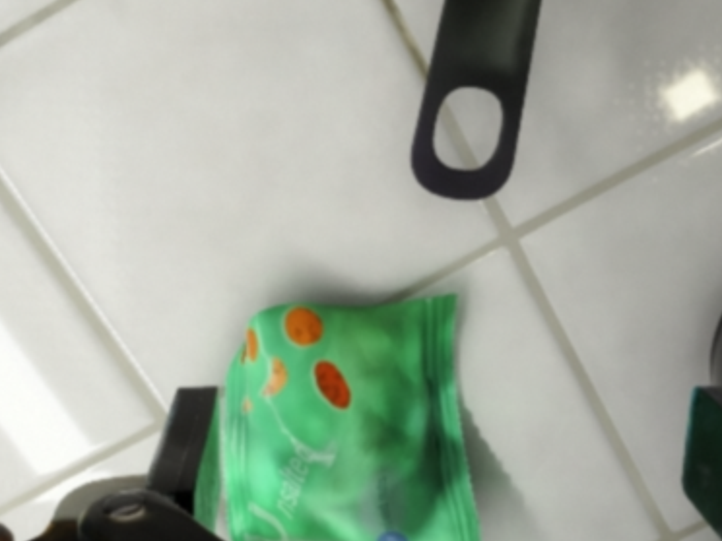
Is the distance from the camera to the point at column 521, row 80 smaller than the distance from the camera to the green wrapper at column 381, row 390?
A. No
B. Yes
B. Yes
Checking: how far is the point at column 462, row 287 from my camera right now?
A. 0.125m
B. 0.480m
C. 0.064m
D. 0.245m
D. 0.245m
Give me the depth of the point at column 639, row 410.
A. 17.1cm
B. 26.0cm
B. 26.0cm
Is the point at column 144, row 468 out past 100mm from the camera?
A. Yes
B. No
A. Yes
